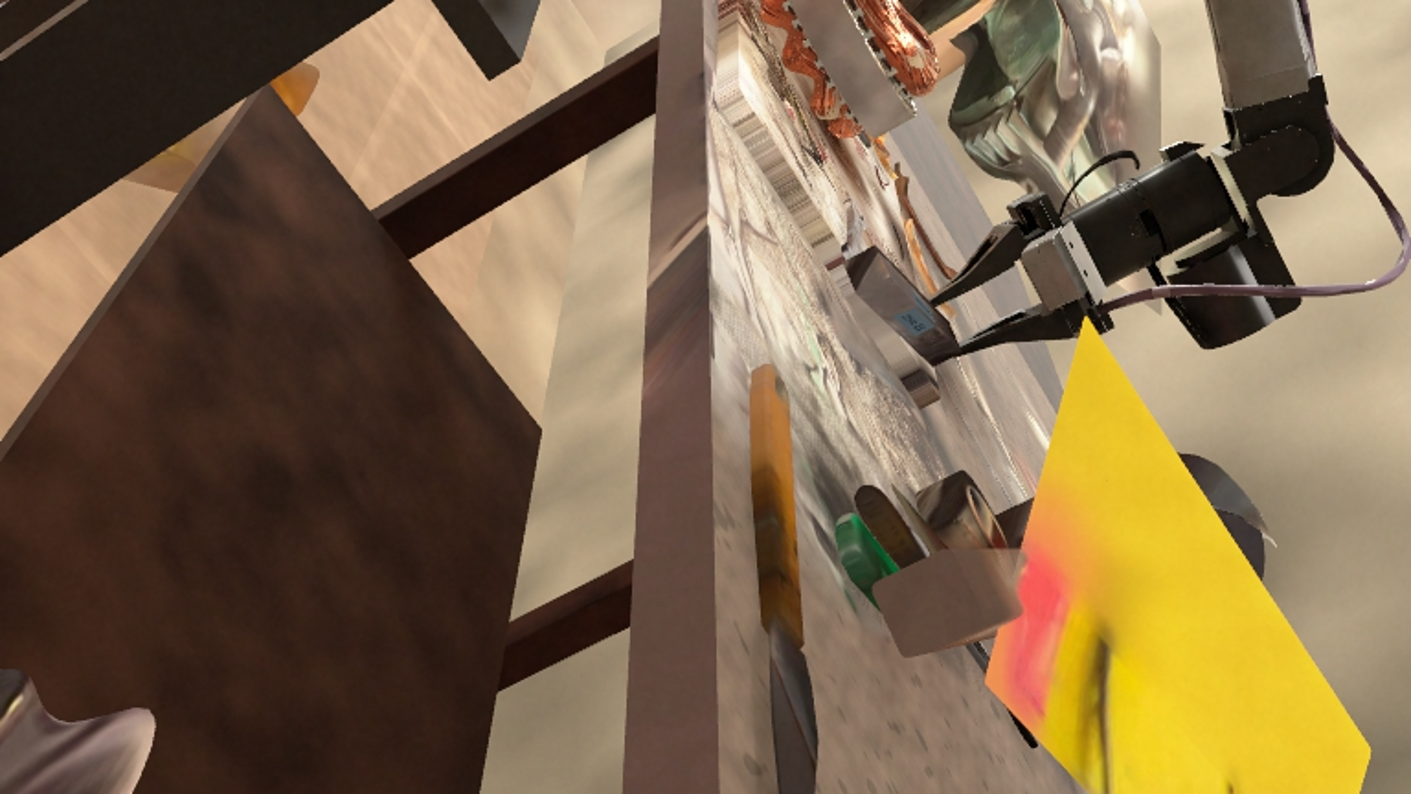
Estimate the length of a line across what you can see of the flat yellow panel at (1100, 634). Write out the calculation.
Actual size ~ 11.1 cm
Edge pixels: (1001, 700), (1236, 545)
Size in the image = sqrt((1236 - 1001)**2 + (700 - 545)**2) = 282 px
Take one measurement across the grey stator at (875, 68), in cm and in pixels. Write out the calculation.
Actual size ~ 9.4 cm
Edge pixels: (788, 68), (940, 68)
Size in the image = 940 - 788 = 152 px
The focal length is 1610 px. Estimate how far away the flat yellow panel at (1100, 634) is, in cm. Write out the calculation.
Distance from the camera = focal length * actual size / size in the image = 1610 * 11.1 / 282 = 63.4 cm
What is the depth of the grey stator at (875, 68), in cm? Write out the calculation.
Distance from the camera = focal length * actual size / size in the image = 1610 * 9.4 / 152 = 99.6 cm
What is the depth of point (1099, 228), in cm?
106.7
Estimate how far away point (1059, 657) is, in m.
0.648
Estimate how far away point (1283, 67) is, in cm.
103.1
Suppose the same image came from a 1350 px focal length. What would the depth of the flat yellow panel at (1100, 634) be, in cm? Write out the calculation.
Distance from the camera = focal length * actual size / size in the image = 1350 * 11.1 / 282 = 53.1 cm
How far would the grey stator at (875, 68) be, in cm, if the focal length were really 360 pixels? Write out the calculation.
Distance from the camera = focal length * actual size / size in the image = 360 * 9.4 / 152 = 22.3 cm
